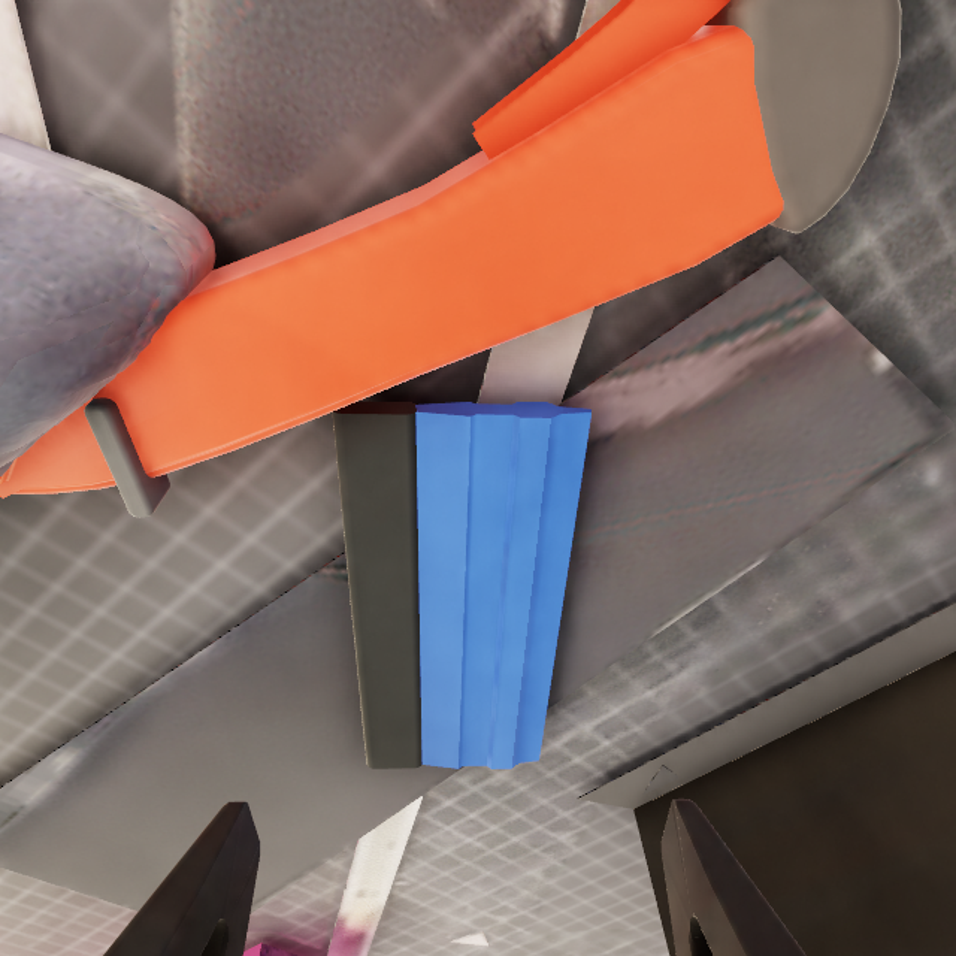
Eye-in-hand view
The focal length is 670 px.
Edge to edge, the blue black ridged block spans 42 mm.
Judging by eye, the orange utility knife is 78 mm from the camera.
Measured in 3D, the distance from the dark grey sheet near (x=765, y=402) to the orange utility knife near (x=571, y=157) is 59 mm.
